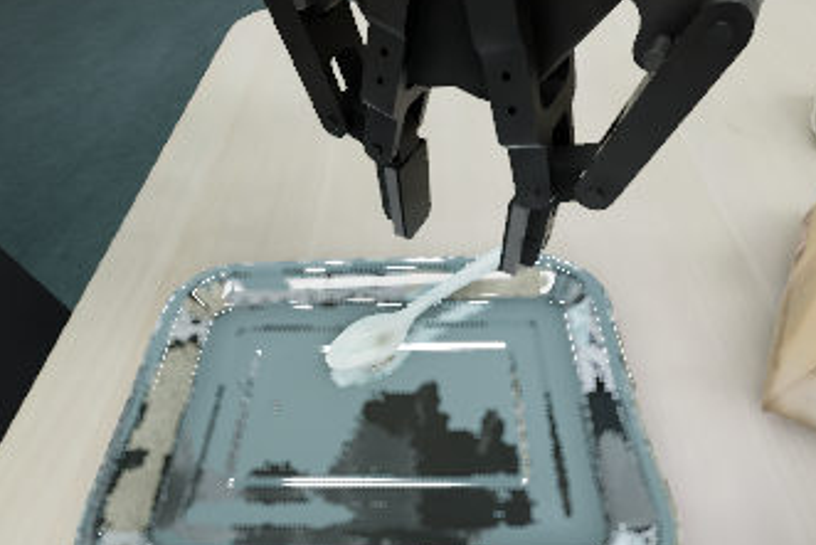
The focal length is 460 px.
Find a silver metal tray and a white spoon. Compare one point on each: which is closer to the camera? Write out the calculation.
Silver metal tray: at (388, 467), depth: about 22.5 cm
White spoon: at (358, 344), depth: about 26.6 cm
Depths: 22.5 < 26.6
Closer to the camera: silver metal tray
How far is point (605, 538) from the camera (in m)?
0.201
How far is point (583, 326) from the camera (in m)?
0.257
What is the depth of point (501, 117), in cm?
12.7
